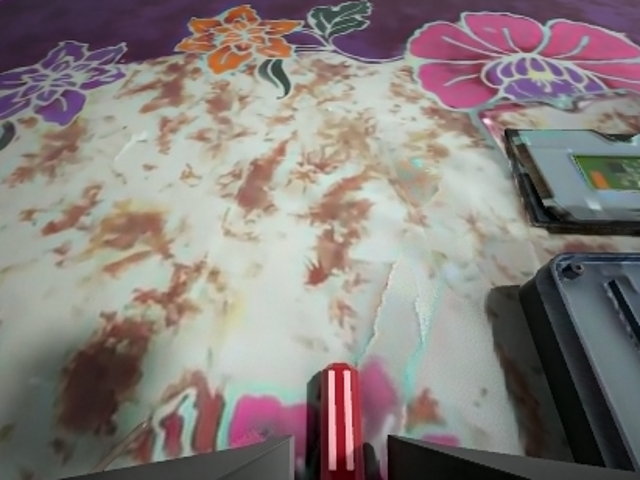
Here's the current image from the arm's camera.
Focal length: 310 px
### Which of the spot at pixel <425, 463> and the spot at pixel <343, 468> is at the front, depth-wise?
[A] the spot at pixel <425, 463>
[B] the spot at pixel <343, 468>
A

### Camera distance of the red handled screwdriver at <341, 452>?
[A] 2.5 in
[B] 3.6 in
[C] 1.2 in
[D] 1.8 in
B

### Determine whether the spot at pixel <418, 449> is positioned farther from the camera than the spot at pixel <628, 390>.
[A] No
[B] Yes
A

